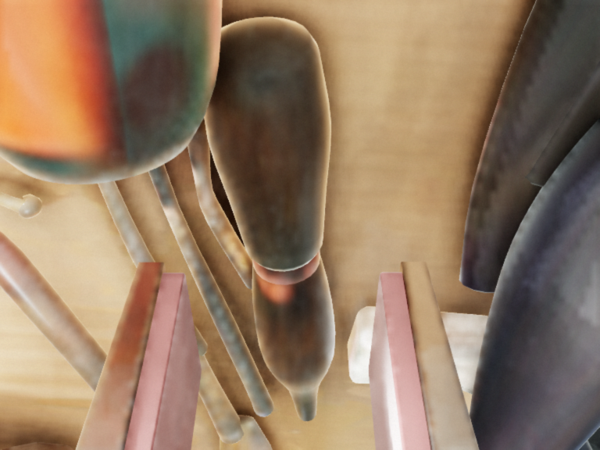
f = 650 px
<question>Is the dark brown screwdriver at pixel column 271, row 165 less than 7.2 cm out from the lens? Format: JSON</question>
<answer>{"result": false}</answer>
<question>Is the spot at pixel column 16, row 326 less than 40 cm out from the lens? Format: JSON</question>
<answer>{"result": true}</answer>
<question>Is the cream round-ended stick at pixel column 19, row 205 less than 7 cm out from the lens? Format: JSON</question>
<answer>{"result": false}</answer>
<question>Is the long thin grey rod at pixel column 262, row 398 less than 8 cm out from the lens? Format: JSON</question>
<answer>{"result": false}</answer>
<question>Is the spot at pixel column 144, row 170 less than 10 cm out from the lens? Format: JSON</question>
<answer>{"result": true}</answer>
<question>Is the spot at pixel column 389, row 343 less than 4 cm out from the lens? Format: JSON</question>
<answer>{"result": false}</answer>
